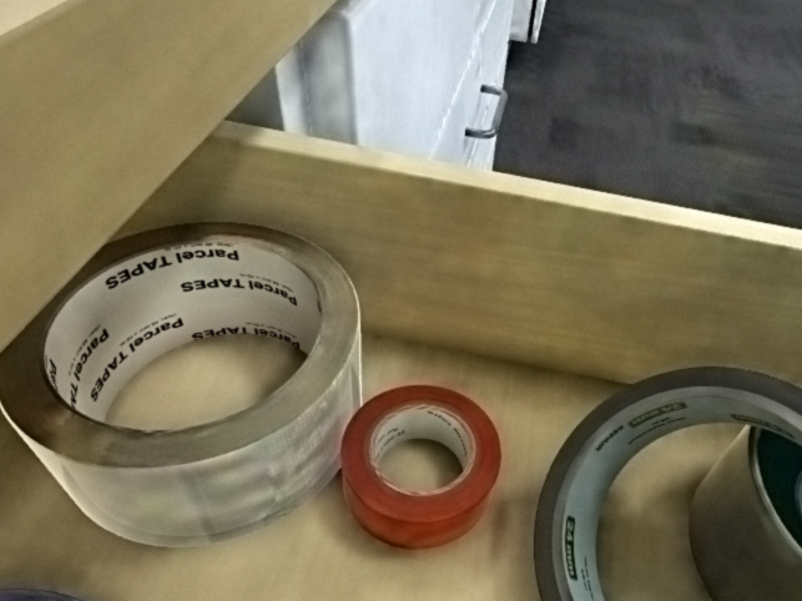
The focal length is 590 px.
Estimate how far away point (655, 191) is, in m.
1.714
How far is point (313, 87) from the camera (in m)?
0.226
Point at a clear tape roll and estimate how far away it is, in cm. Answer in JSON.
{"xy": [200, 493], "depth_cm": 16.3}
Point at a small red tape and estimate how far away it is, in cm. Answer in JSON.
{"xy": [444, 515], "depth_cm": 18.2}
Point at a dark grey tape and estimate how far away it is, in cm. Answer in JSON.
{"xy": [621, 414], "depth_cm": 18.1}
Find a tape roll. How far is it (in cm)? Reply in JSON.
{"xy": [750, 529], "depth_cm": 17.0}
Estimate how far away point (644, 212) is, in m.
0.195
